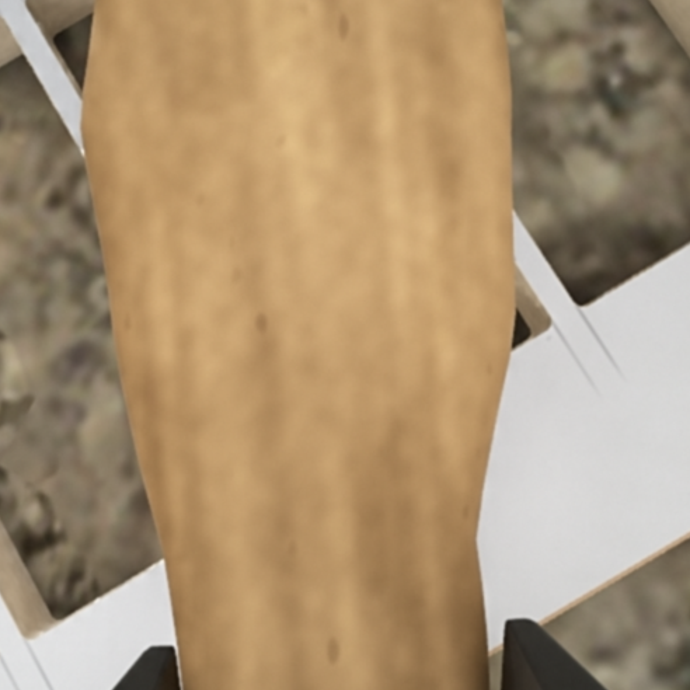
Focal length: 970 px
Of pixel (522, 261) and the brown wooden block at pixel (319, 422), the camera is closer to the brown wooden block at pixel (319, 422).
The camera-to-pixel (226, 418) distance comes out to 3.9 inches.
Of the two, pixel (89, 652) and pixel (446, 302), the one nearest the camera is pixel (446, 302).
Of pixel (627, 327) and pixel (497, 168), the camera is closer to pixel (497, 168).
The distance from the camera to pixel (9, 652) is 6.7 inches.
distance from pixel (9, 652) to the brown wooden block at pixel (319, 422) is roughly 4.0 inches
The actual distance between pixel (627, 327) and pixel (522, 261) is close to 0.9 inches.
